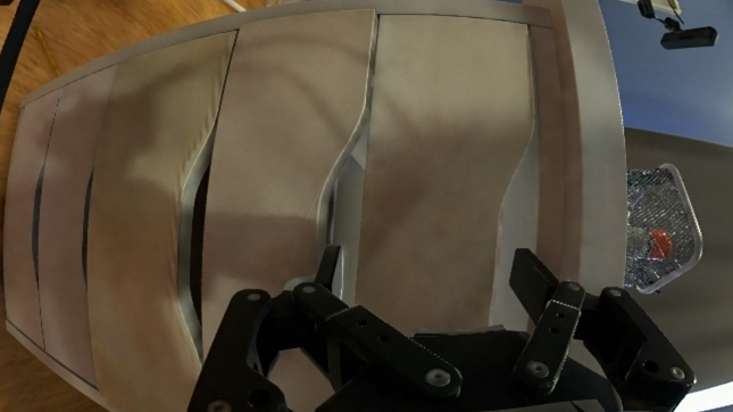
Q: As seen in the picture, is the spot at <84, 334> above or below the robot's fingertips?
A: Below
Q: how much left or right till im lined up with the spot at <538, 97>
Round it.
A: 3 in right
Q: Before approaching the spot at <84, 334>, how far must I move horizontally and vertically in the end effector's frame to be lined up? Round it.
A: 12 in left, 4 in down
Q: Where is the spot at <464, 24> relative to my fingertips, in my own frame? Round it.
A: 1 in right, 5 in up, 2 in forward
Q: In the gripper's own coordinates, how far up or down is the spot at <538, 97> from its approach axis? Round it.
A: 3 in up
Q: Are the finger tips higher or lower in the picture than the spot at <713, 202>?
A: Lower
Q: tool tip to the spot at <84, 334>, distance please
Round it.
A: About 13 in
